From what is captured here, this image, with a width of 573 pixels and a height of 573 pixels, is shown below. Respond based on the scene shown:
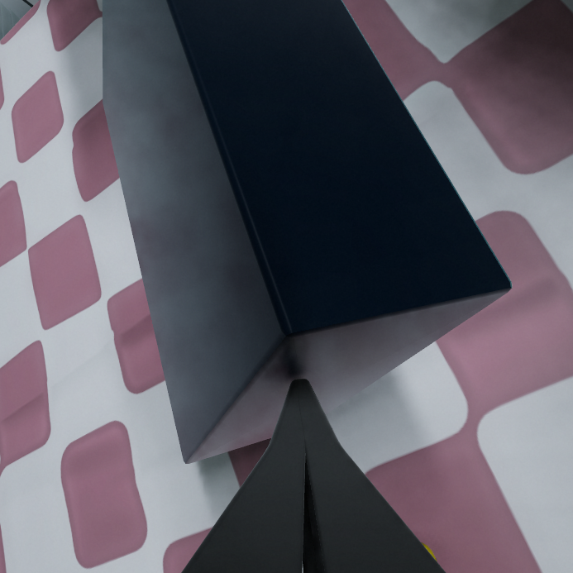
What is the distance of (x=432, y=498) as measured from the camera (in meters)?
0.214

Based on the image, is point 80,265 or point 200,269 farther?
point 80,265

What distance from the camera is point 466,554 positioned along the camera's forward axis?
20.4 cm

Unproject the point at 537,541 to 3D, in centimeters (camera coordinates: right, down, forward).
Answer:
(10.5, 10.7, 19.2)

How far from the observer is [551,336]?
0.204 meters

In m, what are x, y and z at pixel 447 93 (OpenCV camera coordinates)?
(0.089, -0.106, 0.248)

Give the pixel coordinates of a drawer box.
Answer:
[269,60]

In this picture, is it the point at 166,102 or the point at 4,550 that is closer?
the point at 166,102

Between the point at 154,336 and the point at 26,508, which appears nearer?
the point at 154,336

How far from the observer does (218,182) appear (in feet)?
0.381

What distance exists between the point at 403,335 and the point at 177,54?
10.6cm

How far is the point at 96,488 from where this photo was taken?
312 mm

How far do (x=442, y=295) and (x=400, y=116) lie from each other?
0.216ft

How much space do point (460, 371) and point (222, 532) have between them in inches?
6.83

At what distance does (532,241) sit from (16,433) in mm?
387

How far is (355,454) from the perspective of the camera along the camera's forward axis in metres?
0.235

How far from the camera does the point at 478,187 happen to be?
230 mm

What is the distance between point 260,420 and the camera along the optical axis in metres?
0.173
